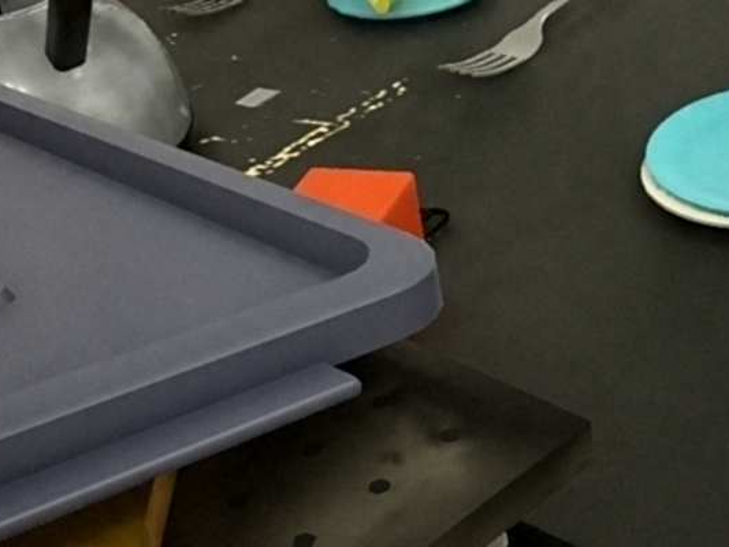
Tell me how far it is between the spot at pixel x=638, y=356 and the spot at pixel x=313, y=271. In inches, please.
about 6.8 inches

Which is the far one, the spot at pixel x=222, y=18 or the spot at pixel x=313, y=271?
the spot at pixel x=222, y=18

Let me know the depth of the fork @ x=529, y=40. In inches, please.
about 31.4 inches

How far would I have to move to get from the fork @ x=529, y=40 to the spot at pixel x=212, y=505 in a straight line? In inches, please.
about 18.2 inches

